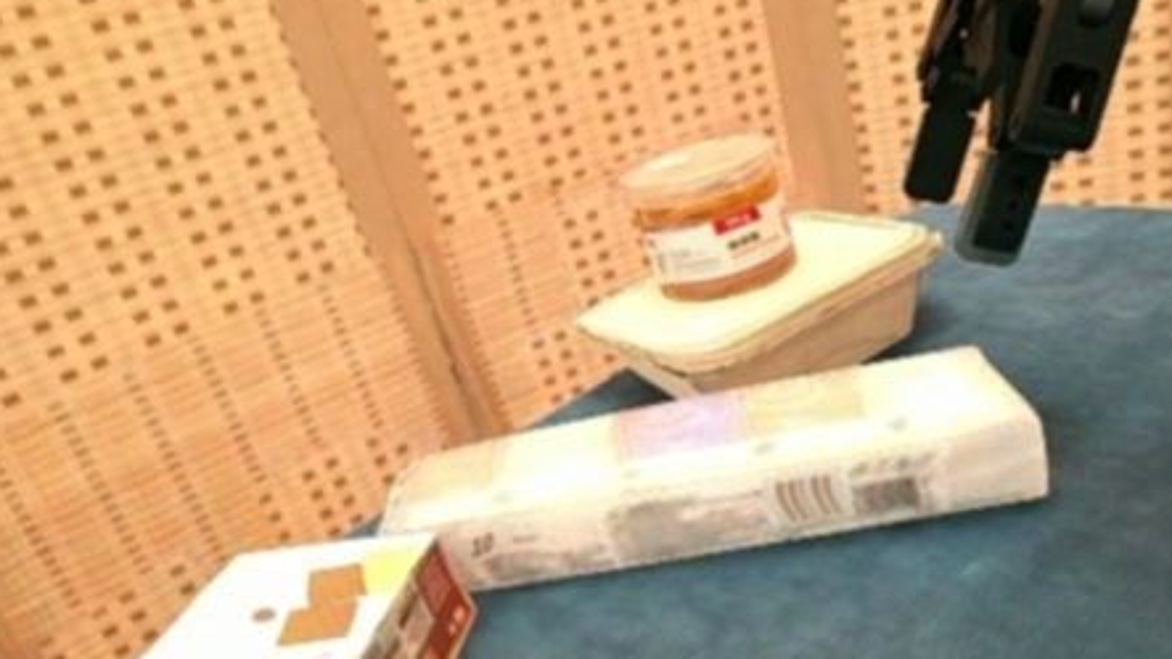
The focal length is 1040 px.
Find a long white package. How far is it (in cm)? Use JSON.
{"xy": [805, 483], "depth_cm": 44.4}
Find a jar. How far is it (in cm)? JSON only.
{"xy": [683, 244], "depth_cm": 59.3}
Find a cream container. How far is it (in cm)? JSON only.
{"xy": [861, 332], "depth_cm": 59.5}
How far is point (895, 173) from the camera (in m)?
0.965
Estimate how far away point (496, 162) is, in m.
0.882
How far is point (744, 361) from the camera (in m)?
0.537
